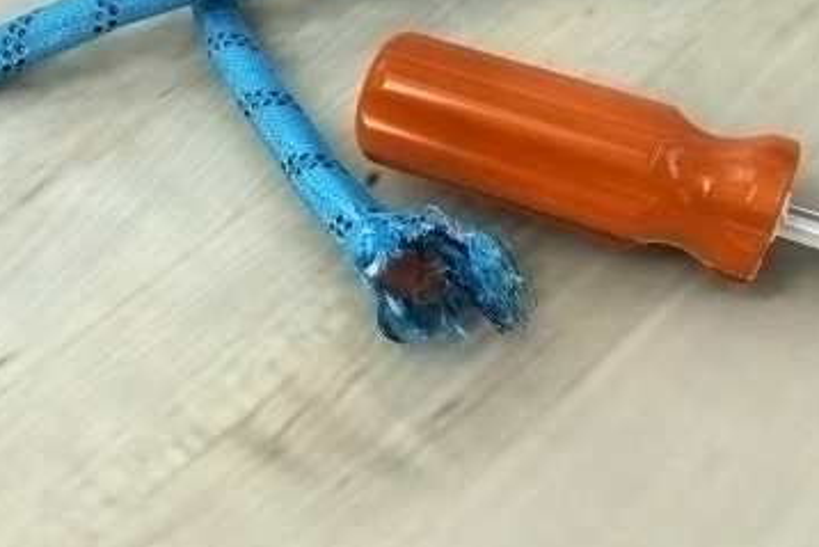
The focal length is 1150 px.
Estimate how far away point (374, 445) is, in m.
0.219
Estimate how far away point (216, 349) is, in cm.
24.1
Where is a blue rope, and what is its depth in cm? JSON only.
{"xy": [355, 213], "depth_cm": 23.5}
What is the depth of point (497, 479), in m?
0.210
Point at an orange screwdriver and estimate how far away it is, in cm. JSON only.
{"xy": [614, 184], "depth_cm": 22.3}
